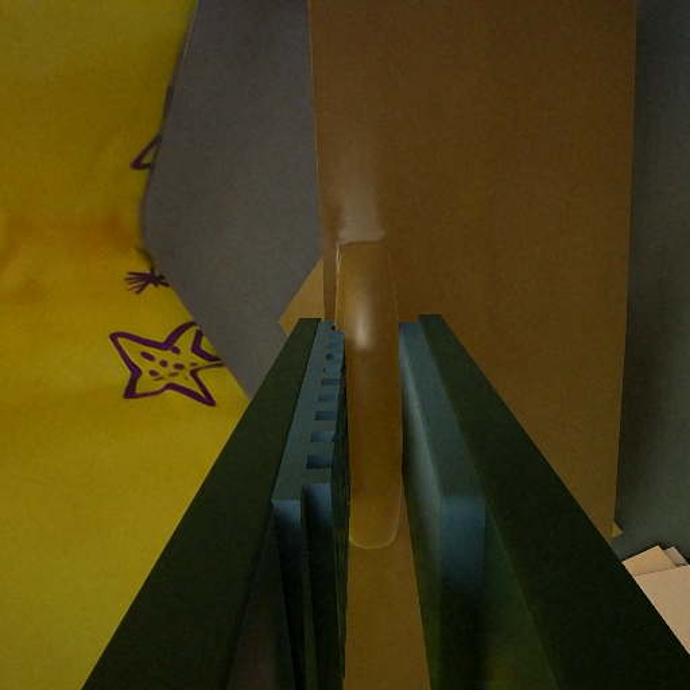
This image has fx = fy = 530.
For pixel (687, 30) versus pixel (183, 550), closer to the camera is pixel (183, 550).
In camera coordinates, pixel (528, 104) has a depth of 111 millimetres.
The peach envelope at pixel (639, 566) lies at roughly 231 millimetres from the camera.
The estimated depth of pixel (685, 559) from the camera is 220 millimetres.
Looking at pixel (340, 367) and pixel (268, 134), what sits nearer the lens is pixel (340, 367).
